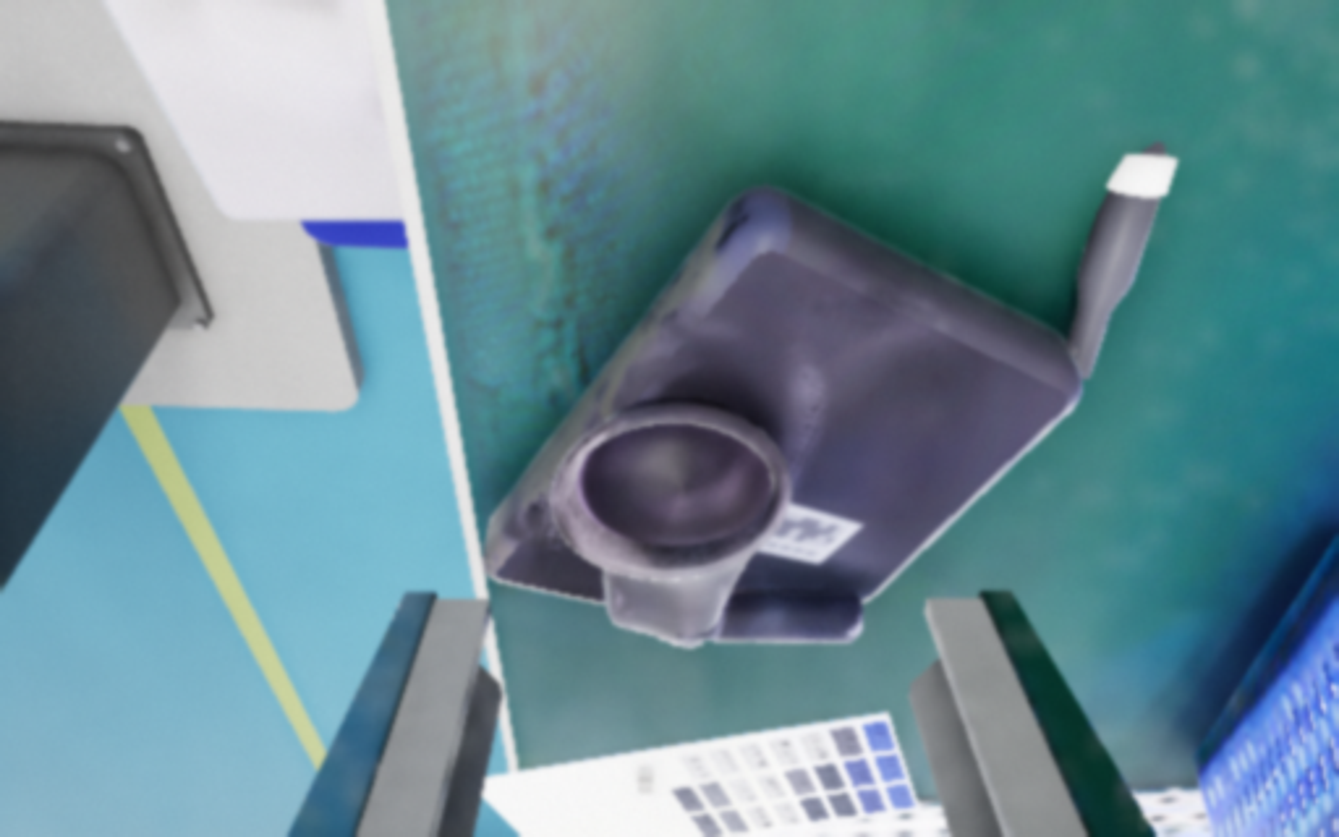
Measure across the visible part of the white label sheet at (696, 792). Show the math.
Actual size: about 16.1 cm
Opposite edges: (507, 822), (904, 761)
Size in the image = sqrt((904 - 507)^2 + (822 - 761)^2) = 402 px
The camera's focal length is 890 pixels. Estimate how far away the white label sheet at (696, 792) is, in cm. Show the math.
Distance = focal length * actual size / size in the image = 890 * 16.1 / 402 = 35.6 cm
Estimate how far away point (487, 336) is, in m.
0.187
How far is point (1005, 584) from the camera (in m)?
0.252
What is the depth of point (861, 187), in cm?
16.3
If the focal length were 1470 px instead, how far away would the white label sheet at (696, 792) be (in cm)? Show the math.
Distance = focal length * actual size / size in the image = 1470 * 16.1 / 402 = 58.9 cm
